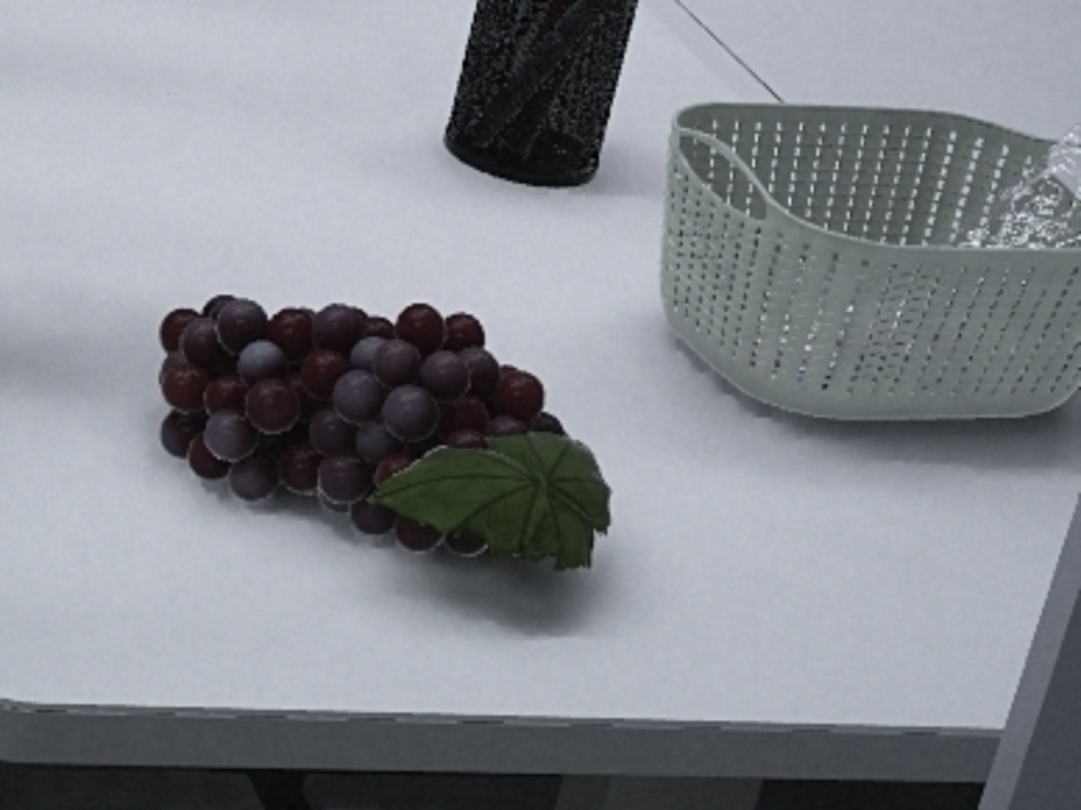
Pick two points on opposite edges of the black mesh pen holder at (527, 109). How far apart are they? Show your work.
Actual size ≈ 7.8 cm
Edges: (468, 42), (618, 76)
Size in the image = √((618 - 468)² + (76 - 42)²) = 154 px
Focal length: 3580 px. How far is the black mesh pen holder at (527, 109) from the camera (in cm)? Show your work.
Depth = focal length · actual size / size in the image = 3580 · 7.8 / 154 = 181.3 cm
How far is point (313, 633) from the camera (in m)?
1.331
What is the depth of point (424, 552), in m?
1.412
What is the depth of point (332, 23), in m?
1.991
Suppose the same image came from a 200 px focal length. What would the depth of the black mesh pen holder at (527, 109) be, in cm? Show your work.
Depth = focal length · actual size / size in the image = 200 · 7.8 / 154 = 10.1 cm
